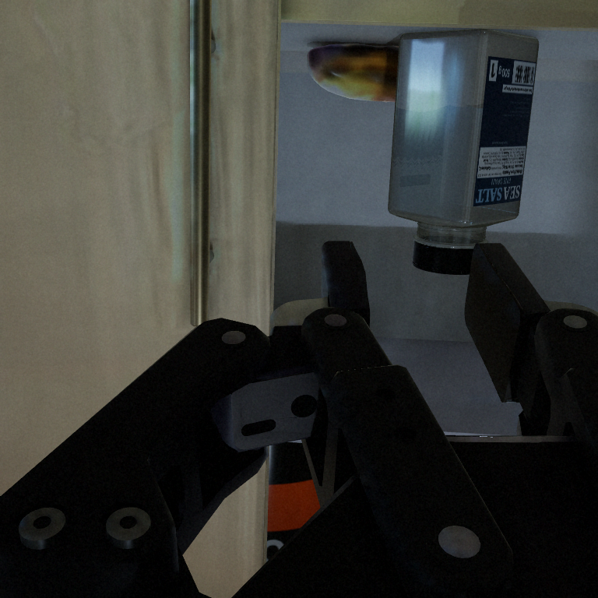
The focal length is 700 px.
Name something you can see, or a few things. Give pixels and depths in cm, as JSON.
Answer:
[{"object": "packet", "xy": [374, 72], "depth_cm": 57.7}, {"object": "salt container", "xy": [462, 103], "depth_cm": 46.0}]

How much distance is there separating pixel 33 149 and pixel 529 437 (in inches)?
16.36

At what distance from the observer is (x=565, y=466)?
9.5 centimetres

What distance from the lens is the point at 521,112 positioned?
1.599 feet

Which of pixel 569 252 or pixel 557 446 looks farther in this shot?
pixel 569 252

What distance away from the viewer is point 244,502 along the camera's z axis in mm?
502

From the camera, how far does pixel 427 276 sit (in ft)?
2.444

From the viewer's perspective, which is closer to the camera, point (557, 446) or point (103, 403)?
point (557, 446)

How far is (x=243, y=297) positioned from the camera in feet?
1.514

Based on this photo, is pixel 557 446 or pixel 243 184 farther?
pixel 243 184

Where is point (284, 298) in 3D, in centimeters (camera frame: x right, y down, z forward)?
(-1.6, 0.0, 76.2)

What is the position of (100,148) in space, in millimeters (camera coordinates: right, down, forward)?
(-126, -95, 441)

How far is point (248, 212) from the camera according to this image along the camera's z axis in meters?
0.446

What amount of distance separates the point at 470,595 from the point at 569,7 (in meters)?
0.426

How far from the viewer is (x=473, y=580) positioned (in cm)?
7.0

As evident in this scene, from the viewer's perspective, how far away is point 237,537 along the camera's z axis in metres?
0.510

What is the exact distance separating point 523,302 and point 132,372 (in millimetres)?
382

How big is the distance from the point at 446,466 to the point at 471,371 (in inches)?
24.13
